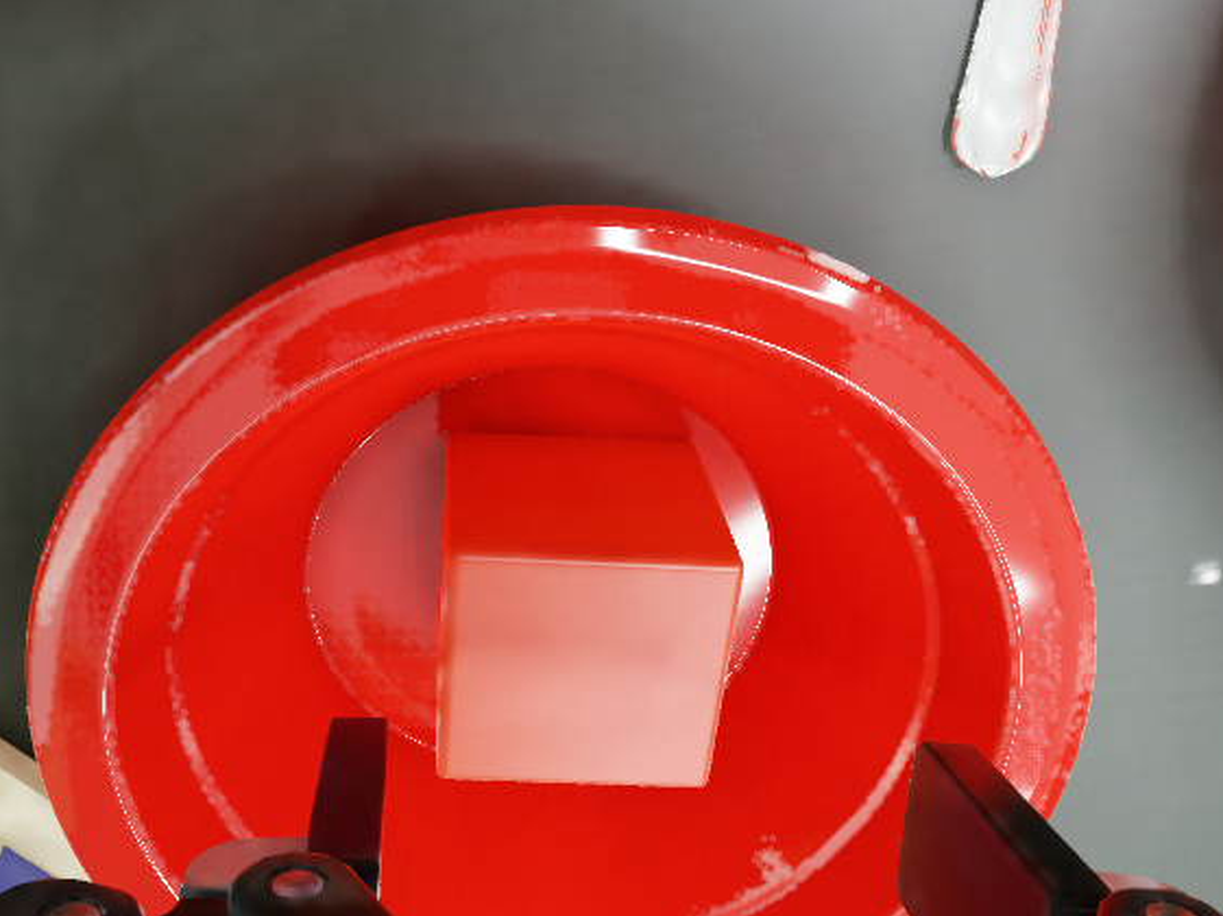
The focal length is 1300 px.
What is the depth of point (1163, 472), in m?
0.252
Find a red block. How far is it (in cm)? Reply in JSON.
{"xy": [561, 563], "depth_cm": 20.3}
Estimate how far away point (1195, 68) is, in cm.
21.8
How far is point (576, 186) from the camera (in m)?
0.226
